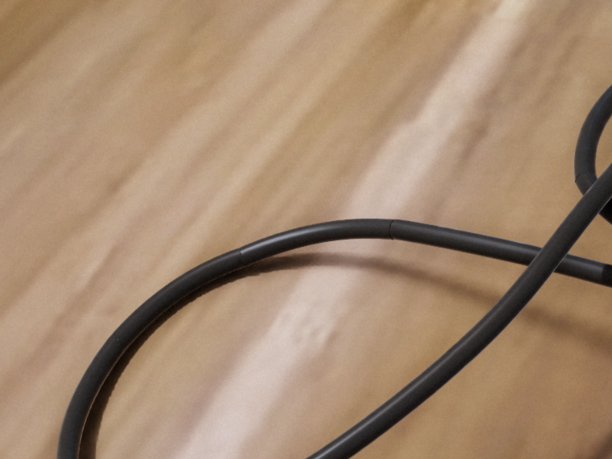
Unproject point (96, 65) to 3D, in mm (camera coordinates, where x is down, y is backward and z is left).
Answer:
(-34, -465, 43)

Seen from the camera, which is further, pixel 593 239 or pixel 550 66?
pixel 550 66

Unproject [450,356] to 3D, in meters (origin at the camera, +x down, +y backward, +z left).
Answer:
(0.020, -0.352, -0.022)

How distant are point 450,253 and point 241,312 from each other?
40 millimetres

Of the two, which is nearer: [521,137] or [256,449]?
[256,449]

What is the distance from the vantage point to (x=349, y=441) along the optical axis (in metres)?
0.345

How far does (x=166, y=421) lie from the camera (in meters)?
0.391

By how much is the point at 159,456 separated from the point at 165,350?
0.082 feet

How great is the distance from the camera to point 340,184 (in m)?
0.433

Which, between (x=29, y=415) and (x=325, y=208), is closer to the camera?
(x=29, y=415)

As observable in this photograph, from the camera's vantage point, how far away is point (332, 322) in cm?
40.6

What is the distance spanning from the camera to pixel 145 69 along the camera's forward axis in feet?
1.520

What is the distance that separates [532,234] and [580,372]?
0.036 m

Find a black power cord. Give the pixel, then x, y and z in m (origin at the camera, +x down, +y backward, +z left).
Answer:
(181, 286), at (0.010, -0.410, 0.022)

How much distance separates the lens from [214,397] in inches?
15.52

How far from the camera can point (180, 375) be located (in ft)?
1.308

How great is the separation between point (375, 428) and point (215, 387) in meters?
0.056

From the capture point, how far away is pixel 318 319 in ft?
1.334
